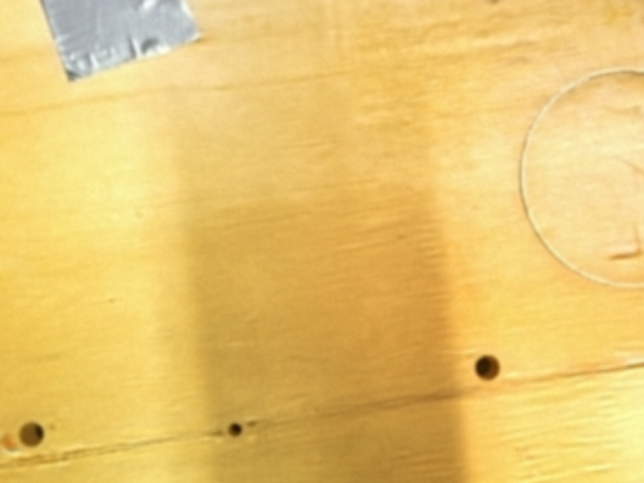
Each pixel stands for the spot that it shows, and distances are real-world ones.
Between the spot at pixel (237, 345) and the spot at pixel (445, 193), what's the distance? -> 4 in
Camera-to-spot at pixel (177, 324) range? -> 10 in
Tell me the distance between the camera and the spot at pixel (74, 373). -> 10 in
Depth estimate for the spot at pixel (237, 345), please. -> 10 in
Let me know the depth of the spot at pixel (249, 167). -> 10 in
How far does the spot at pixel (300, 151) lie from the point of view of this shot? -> 10 in
